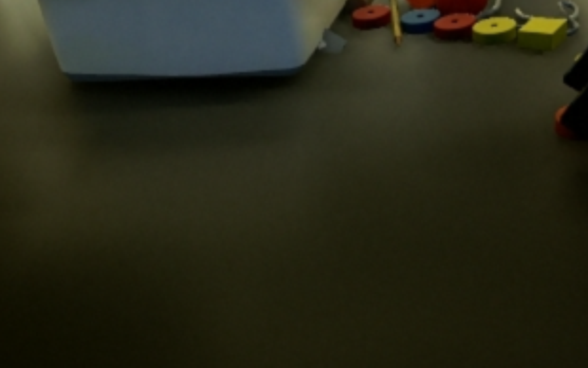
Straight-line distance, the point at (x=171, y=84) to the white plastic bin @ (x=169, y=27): 55 mm.
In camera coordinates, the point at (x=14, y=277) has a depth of 512 mm.
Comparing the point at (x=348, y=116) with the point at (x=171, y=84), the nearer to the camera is the point at (x=348, y=116).
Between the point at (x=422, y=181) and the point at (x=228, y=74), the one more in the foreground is the point at (x=422, y=181).
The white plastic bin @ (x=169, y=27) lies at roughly 703 mm from the camera.
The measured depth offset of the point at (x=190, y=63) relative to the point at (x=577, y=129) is 204 mm.
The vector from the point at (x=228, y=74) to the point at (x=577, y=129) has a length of 311 mm.
